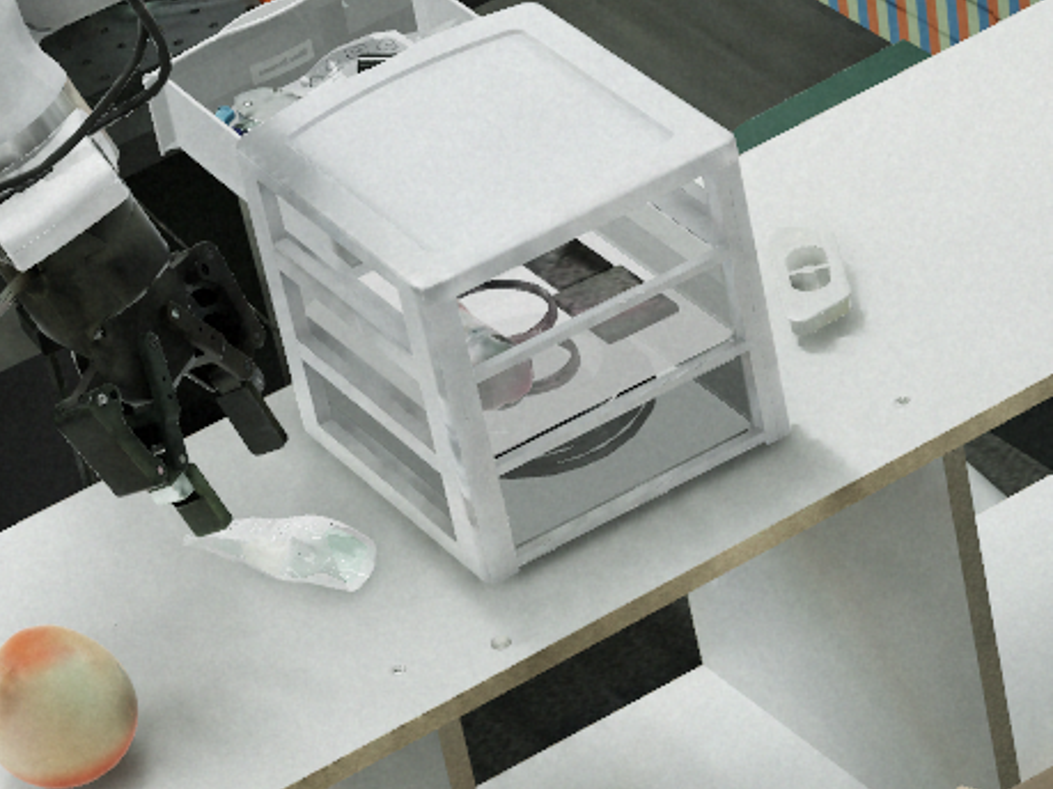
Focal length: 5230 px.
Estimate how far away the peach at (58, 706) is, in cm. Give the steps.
Real span: about 7.3 cm
Edges: (22, 779), (92, 640)
Apparent span = sqrt((92 - 22)^2 + (779 - 640)^2) = 156 px
Distance from the camera = focal length * real span / apparent span = 5230 * 7.3 / 156 = 244.7 cm
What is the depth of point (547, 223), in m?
2.472
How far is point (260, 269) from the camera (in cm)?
434.6
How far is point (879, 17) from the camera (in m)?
4.115
